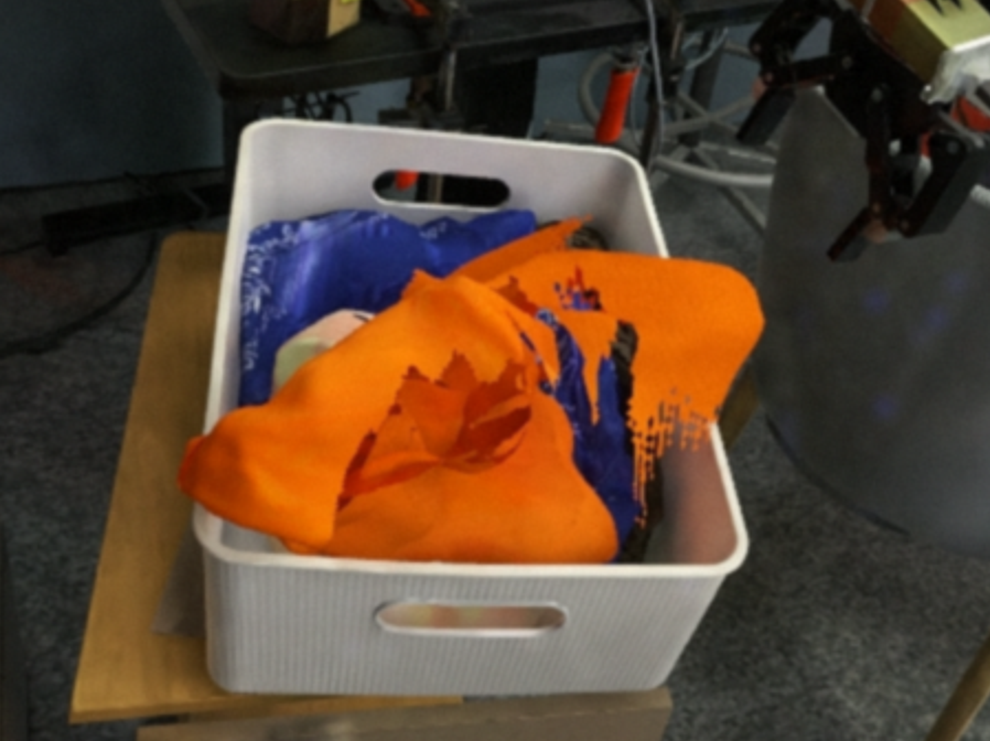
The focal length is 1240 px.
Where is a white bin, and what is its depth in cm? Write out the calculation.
Pixel: (303, 647)
Endpoints: (207, 641), (745, 526)
Size in the image = √((745 - 207)² + (641 - 526)²) = 550 px
Real size ≈ 29.5 cm
Depth = focal length × real size / size in the image = 1240 × 29.5 / 550 = 66.5 cm
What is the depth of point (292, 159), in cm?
90.6
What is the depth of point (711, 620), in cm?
163.8
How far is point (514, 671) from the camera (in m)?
0.710
